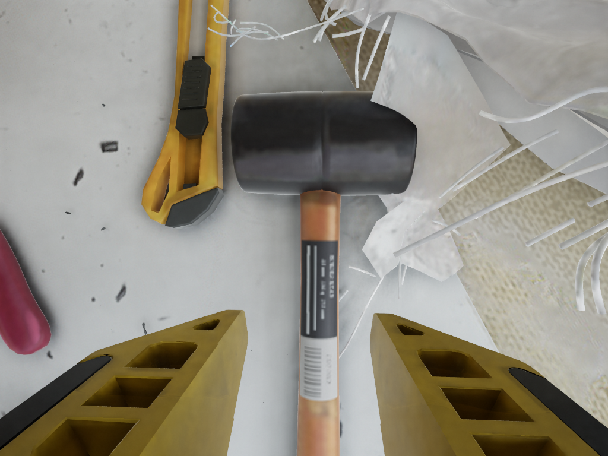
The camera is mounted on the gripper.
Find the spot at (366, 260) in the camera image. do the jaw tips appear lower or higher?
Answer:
lower
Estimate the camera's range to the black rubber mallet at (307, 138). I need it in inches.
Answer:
4.7 inches
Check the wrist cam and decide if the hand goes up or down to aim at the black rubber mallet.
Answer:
up
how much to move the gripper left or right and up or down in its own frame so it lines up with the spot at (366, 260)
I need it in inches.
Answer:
right 1.1 inches, then down 0.8 inches
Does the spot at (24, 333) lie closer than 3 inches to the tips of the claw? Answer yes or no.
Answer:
no
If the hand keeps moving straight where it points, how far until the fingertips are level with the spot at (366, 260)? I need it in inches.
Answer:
2.5 inches
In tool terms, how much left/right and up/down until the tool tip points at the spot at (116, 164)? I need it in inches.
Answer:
left 4.2 inches, then up 0.7 inches
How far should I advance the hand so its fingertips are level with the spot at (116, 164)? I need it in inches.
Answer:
3.6 inches
